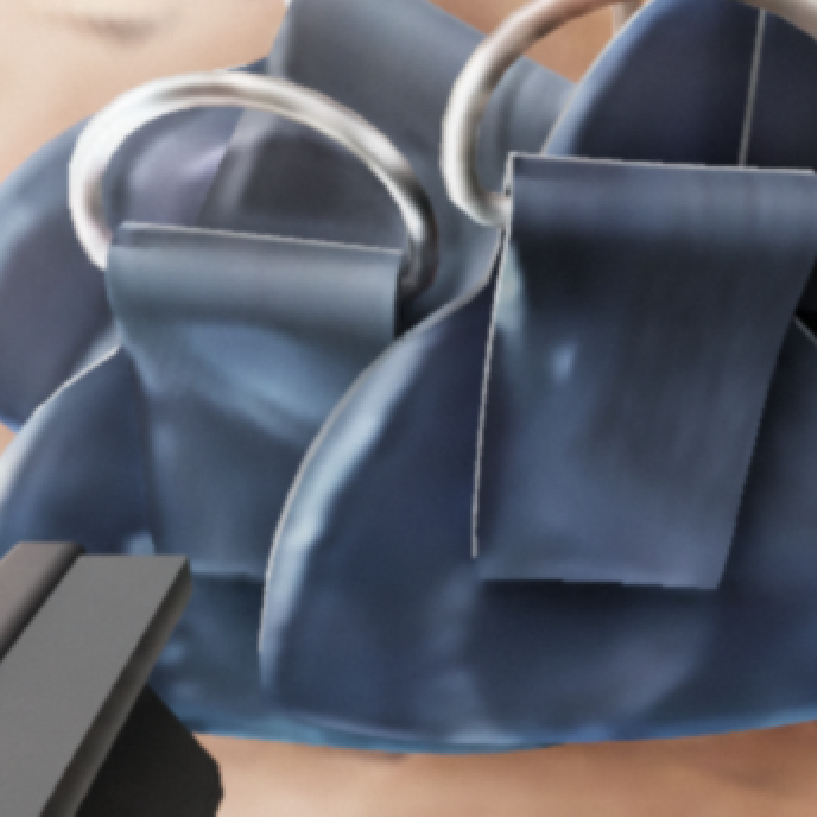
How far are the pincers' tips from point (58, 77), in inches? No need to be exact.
2 inches
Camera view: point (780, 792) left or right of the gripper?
right
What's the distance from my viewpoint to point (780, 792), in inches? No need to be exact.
4 inches
